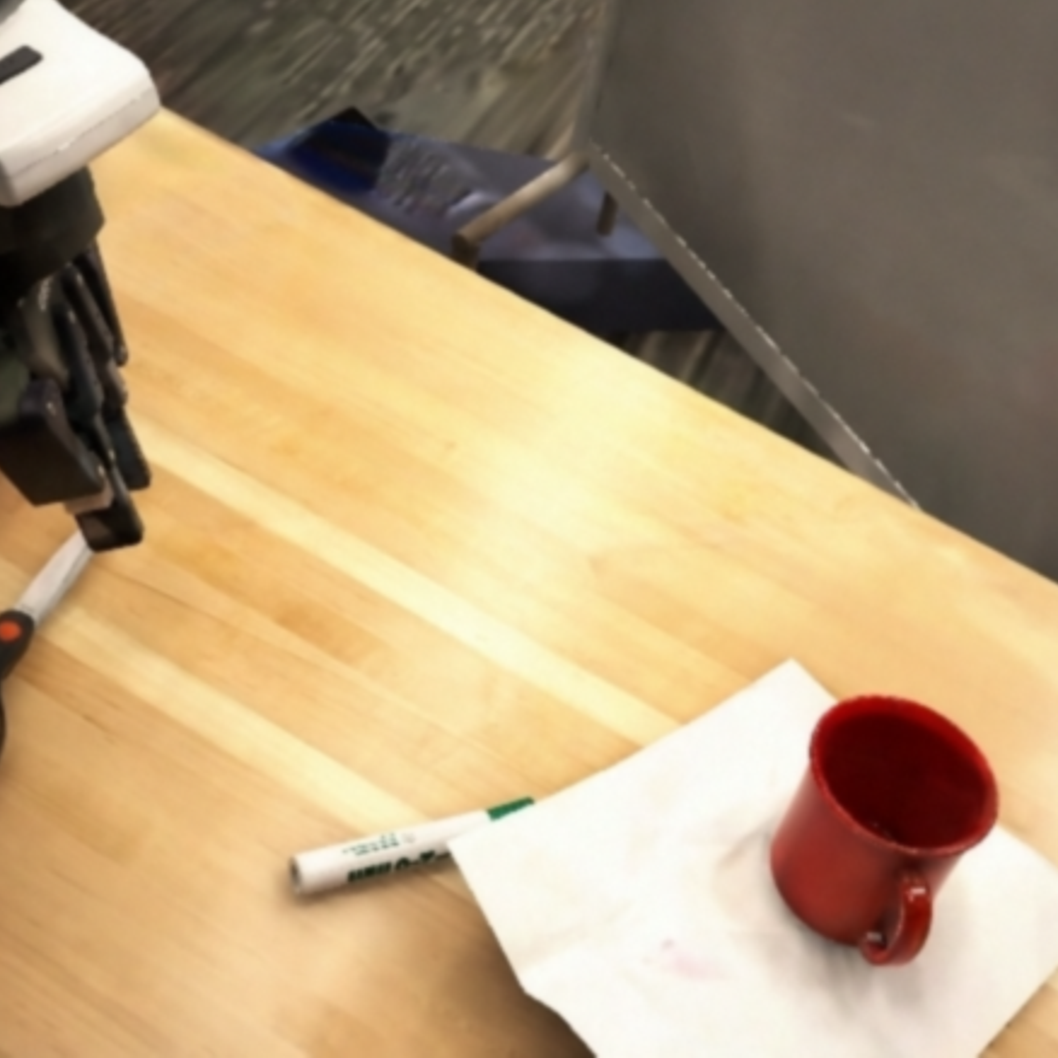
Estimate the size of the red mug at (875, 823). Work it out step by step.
True size ≈ 11.5 cm
Endpoints: (814, 931), (939, 715)
Size in pixels = √((939 − 814)² + (931 − 715)²) = 250 px
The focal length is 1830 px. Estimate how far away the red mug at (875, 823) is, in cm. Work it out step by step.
Depth = focal length × true size ÷ size in pixels = 1830 × 11.5 ÷ 250 = 84.2 cm
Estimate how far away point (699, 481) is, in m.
1.070
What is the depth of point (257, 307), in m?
1.088
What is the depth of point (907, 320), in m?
2.245
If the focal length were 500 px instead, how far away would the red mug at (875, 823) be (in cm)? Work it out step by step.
Depth = focal length × true size ÷ size in pixels = 500 × 11.5 ÷ 250 = 23.0 cm
